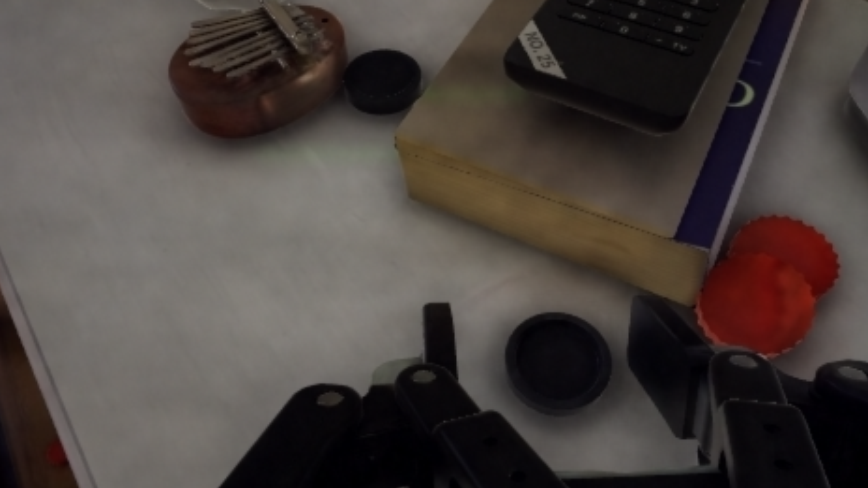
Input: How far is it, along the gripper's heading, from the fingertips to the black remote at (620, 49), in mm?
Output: Roughly 38mm
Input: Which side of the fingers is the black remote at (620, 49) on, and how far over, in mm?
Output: Right: 27mm
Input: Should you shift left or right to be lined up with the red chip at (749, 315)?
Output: Right
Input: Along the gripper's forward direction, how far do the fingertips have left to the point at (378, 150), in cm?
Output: Roughly 8cm
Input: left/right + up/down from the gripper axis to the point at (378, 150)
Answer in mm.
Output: Left: 48mm and up: 38mm
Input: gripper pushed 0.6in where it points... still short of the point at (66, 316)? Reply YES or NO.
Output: YES
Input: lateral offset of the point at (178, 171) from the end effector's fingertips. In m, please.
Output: Left: 0.12m
